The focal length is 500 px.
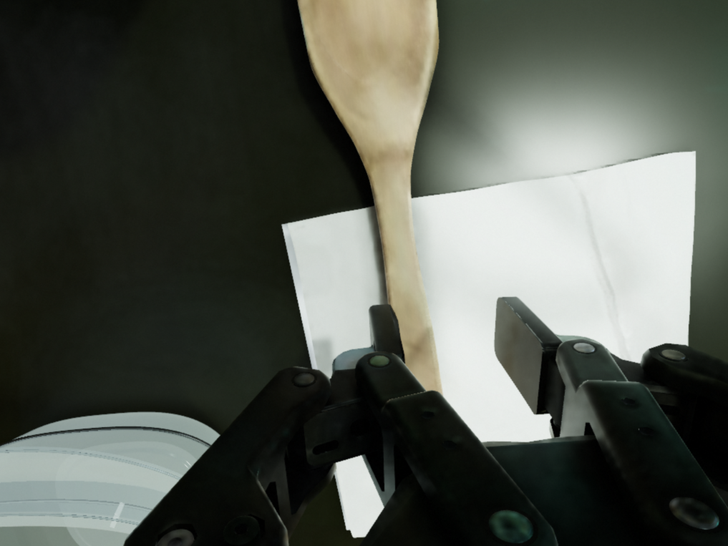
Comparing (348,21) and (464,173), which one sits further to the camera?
(464,173)

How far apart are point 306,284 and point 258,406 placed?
0.345 ft

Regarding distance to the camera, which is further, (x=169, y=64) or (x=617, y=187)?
(x=617, y=187)

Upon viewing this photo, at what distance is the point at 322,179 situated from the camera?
197 millimetres

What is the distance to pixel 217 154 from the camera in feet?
0.627

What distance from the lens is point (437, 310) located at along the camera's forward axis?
0.708 feet

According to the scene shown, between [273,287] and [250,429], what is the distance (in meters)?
0.115

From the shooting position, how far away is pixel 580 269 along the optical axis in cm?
21.5

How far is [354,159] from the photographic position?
0.196 meters

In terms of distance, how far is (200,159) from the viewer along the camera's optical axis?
0.191 meters

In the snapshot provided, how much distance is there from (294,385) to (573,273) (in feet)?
0.486

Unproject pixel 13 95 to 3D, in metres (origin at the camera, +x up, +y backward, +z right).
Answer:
(0.065, -0.179, -0.129)

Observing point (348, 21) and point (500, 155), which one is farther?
point (500, 155)

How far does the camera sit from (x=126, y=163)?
0.622 feet

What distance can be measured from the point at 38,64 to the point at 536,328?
0.193 m

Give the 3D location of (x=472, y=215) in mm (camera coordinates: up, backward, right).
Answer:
(23, -204, 44)

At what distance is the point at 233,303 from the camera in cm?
21.0

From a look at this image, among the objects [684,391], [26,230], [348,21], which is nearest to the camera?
[684,391]

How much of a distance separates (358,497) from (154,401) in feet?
0.352

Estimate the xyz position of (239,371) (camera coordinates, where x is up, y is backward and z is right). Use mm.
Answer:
(-44, -220, -56)

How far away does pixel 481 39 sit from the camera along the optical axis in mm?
186

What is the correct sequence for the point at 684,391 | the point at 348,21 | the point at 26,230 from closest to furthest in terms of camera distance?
the point at 684,391, the point at 348,21, the point at 26,230

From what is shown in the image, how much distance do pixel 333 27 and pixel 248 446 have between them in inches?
5.56
